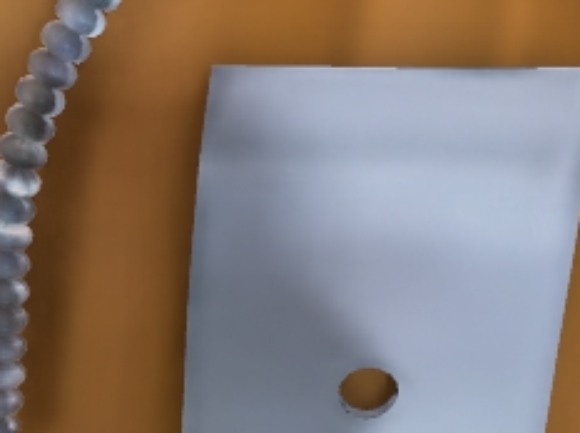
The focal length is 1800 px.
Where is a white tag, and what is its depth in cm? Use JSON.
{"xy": [426, 260], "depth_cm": 13.9}
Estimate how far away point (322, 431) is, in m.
0.146
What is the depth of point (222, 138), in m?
0.136
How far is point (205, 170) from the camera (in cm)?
13.7
